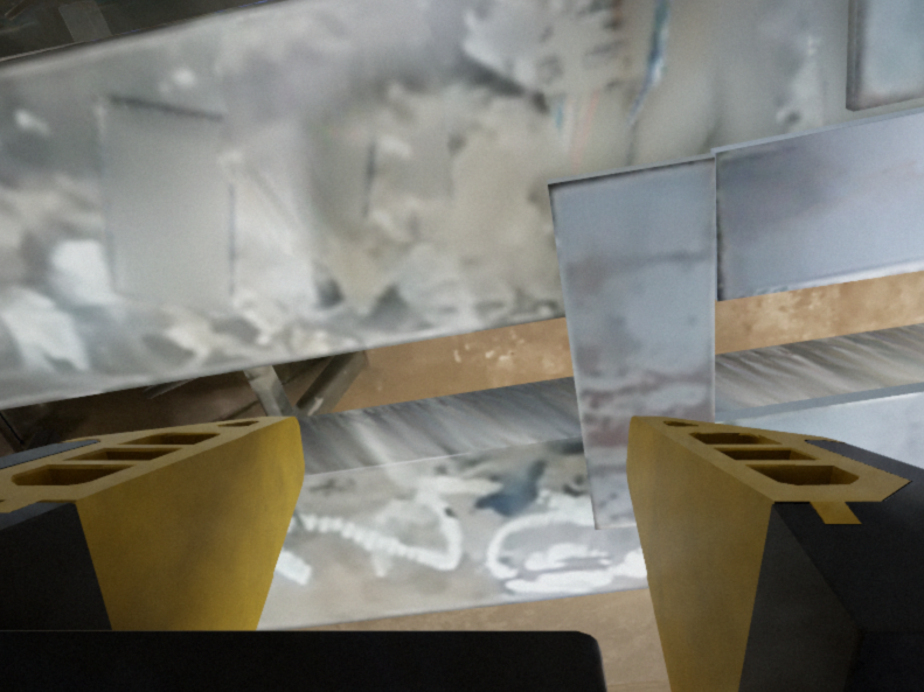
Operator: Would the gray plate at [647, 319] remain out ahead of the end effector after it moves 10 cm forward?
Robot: no
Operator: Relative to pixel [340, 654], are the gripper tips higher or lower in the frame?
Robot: higher
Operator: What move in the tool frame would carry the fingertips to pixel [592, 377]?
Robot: right by 3.4 cm, down by 1.5 cm, forward by 6.1 cm
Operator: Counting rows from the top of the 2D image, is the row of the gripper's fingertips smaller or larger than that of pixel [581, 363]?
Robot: larger
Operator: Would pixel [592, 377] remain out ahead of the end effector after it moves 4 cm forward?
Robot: yes
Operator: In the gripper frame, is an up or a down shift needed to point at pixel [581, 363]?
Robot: down
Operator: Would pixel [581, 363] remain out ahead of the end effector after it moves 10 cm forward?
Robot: no
